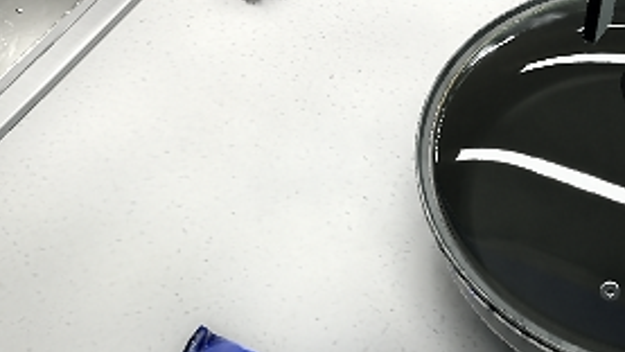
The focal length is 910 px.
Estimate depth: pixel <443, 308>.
538 mm
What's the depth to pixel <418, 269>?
555 mm
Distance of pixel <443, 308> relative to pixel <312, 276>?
83 mm
